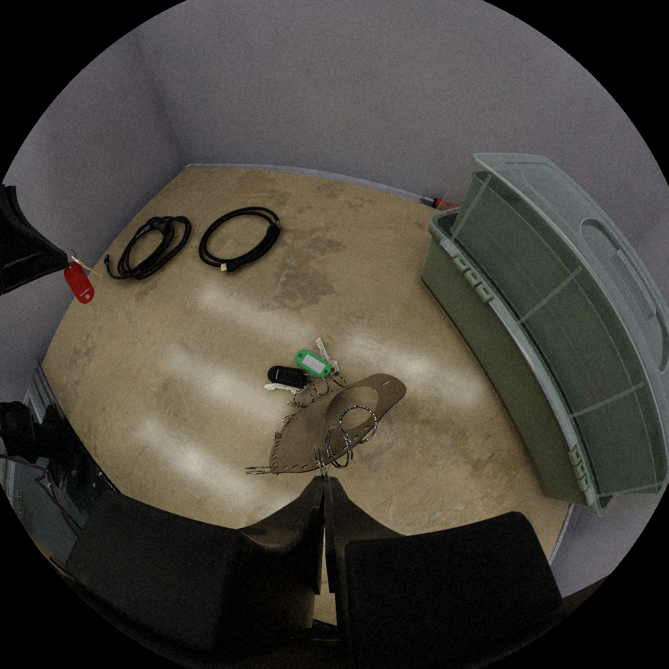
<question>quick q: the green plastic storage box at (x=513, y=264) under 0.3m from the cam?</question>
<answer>yes</answer>
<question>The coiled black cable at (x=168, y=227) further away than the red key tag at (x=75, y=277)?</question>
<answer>yes</answer>
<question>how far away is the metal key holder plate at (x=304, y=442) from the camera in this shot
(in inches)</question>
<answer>I'd say 6.7in.</answer>
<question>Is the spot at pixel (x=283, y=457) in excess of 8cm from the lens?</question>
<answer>yes</answer>
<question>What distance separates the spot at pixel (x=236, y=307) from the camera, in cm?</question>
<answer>Approximately 34.9cm.</answer>
